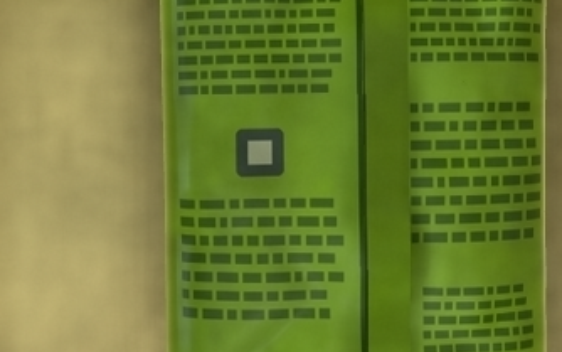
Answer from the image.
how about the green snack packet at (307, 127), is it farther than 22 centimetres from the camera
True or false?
false
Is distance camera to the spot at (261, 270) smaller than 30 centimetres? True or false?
true
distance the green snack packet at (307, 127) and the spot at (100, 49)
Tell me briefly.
Best guess: 5.1 centimetres.
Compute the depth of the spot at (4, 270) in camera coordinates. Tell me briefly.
I'd estimate 14.1 centimetres.
